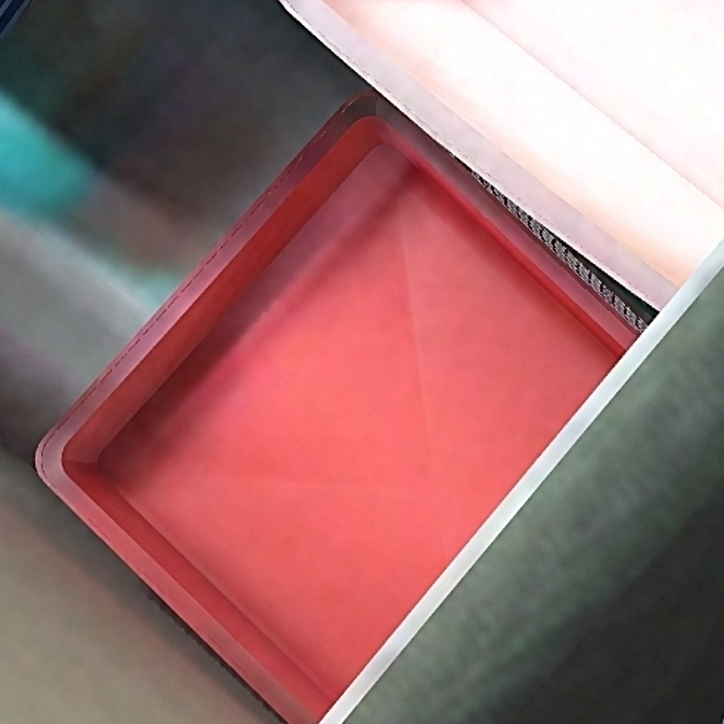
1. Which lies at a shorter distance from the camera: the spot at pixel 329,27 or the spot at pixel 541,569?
the spot at pixel 541,569
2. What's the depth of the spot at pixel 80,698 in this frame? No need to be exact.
1.7 meters
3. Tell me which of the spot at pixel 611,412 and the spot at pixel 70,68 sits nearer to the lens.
the spot at pixel 611,412
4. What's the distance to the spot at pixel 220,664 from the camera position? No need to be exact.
2.0 meters
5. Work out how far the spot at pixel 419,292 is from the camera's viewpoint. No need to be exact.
2.0 meters
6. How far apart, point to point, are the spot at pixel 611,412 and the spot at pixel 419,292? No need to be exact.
0.7 meters
